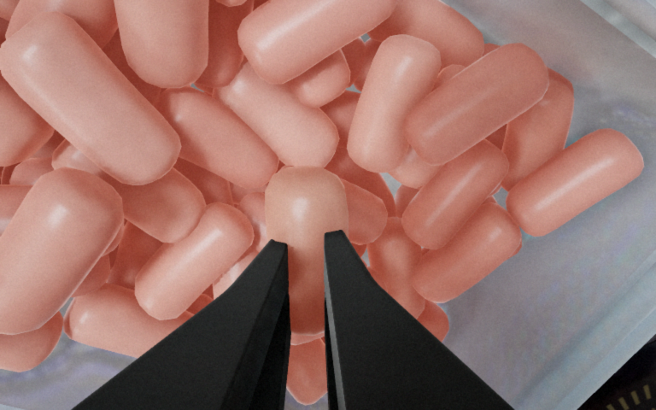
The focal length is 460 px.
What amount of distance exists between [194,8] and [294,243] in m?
0.053

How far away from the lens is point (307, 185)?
9.7cm

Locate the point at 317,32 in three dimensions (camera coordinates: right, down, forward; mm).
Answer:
(-2, -40, 107)

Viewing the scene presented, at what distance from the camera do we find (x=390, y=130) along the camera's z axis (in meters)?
0.130

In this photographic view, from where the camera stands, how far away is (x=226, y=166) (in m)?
0.128

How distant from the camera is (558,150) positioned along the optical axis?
0.475 ft

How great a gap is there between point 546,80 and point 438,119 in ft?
0.095

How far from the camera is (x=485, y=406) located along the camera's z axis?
0.046 m

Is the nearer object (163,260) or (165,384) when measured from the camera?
(165,384)

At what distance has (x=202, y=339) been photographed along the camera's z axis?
0.062m

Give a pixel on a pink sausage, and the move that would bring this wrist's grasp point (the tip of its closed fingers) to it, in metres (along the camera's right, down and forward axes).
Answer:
(46, 81), offset (-0.050, -0.034, -0.023)

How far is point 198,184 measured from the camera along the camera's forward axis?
0.445ft

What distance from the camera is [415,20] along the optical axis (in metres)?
0.134

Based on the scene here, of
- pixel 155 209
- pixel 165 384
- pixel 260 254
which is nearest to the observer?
pixel 165 384

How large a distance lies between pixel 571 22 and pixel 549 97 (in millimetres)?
29

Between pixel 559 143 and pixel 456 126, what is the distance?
0.146 feet

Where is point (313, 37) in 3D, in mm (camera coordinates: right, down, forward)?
(-3, -39, 107)

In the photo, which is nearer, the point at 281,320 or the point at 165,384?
the point at 165,384
